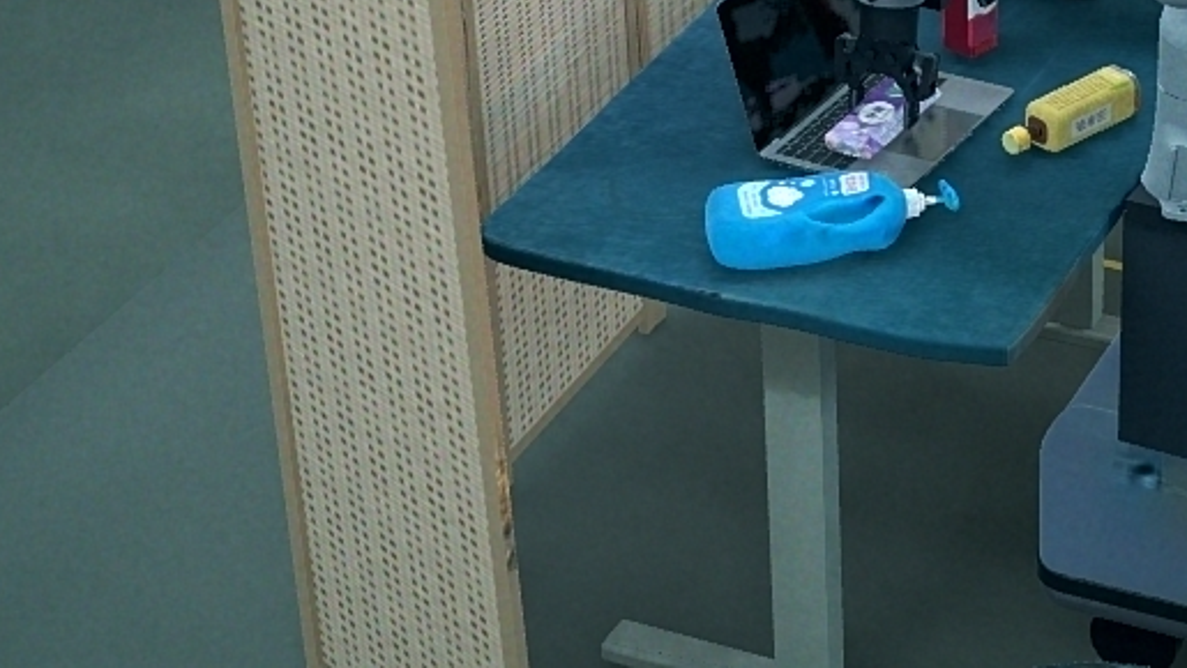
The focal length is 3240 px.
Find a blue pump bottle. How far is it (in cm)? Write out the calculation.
Position in the image: (791, 238)
Opposite edges: (705, 231), (907, 208)
Size in pixels = √((907 - 705)² + (231 - 208)²) = 203 px
Physical size ≈ 24.4 cm
Distance from the camera = focal length × physical size / size in pixels = 3240 × 24.4 / 203 = 389.4 cm
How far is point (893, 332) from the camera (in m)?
3.722
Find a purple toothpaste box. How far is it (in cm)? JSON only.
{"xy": [876, 120], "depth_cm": 408.3}
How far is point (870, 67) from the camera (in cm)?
409.0
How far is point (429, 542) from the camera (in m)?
4.034
